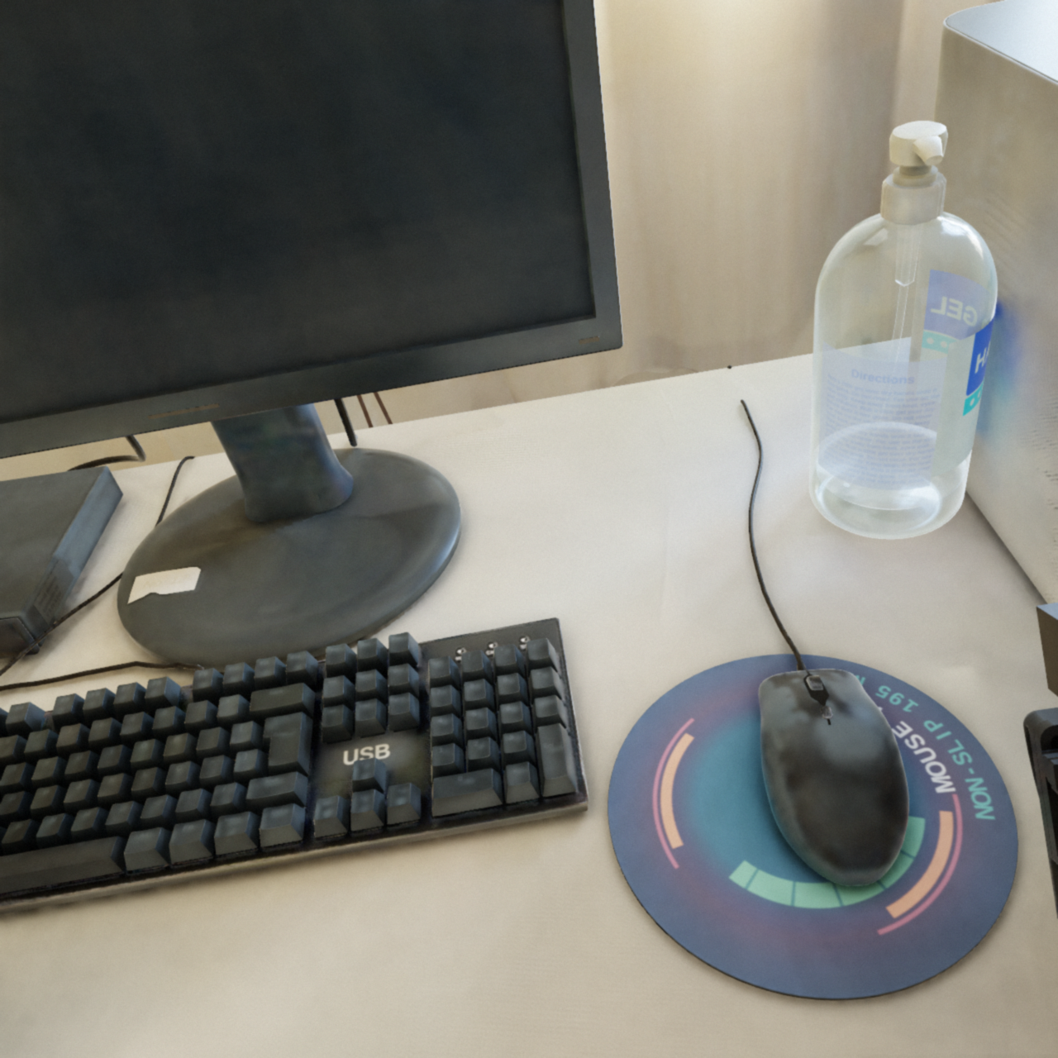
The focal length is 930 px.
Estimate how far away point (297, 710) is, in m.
0.532
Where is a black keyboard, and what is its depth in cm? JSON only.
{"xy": [136, 780], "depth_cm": 51.1}
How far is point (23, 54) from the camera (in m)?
0.425
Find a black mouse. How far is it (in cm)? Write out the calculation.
Location: (832, 817)
Opposite edges: (807, 670), (861, 885)
Apparent size = sqrt((861 - 807)**2 + (885 - 670)**2) = 222 px
Actual size ~ 10.9 cm
Depth = focal length * actual size / apparent size = 930 * 10.9 / 222 = 45.7 cm
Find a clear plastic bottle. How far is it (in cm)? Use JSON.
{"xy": [884, 353], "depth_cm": 50.8}
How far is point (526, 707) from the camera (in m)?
0.511
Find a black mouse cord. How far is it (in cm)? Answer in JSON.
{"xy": [757, 480], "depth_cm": 66.0}
